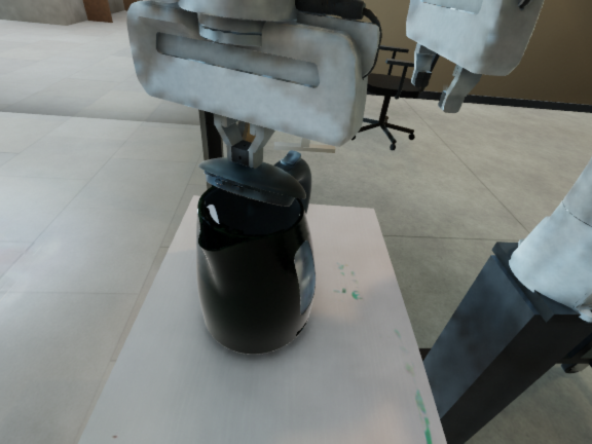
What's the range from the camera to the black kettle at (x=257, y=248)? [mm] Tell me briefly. Estimated at 310 mm.
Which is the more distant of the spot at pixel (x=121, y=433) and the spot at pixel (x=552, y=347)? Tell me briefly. Farther: the spot at pixel (x=552, y=347)
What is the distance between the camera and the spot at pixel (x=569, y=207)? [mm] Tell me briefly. Depth: 481 mm.
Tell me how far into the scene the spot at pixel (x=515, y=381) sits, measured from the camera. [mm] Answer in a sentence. That's 672 mm.
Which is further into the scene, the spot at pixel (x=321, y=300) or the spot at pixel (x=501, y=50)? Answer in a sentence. The spot at pixel (x=321, y=300) lies farther out.
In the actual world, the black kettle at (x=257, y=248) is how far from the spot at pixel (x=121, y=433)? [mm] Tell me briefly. roughly 253 mm
